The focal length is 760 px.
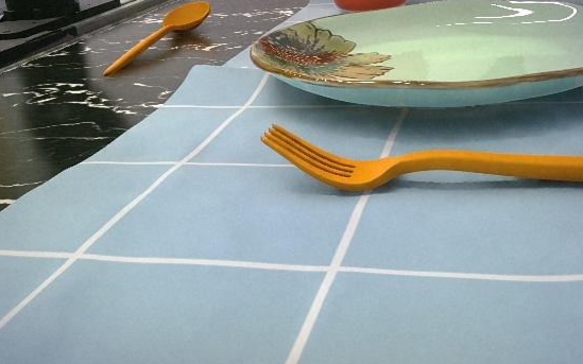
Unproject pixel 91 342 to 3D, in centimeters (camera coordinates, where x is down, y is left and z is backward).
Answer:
(4.0, 5.0, -19.0)

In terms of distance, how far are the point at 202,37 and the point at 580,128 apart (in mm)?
355

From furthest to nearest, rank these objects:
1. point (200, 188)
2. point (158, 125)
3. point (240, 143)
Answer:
point (158, 125) > point (240, 143) > point (200, 188)

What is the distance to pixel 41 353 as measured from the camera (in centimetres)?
18.6

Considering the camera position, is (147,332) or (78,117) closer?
(147,332)

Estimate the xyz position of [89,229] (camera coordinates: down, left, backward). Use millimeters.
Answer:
(16, 67, -253)

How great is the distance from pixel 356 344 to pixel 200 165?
0.480ft

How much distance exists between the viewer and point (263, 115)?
1.204 ft

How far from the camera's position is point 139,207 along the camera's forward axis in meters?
0.27

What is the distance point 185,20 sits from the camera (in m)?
0.63

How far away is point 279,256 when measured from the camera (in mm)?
224

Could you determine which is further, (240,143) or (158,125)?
(158,125)

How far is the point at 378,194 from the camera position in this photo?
0.848ft

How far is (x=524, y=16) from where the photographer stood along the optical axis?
1.463 feet

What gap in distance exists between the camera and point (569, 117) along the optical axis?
317 millimetres

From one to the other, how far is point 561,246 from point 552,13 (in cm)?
26.1

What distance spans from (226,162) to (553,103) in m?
0.15
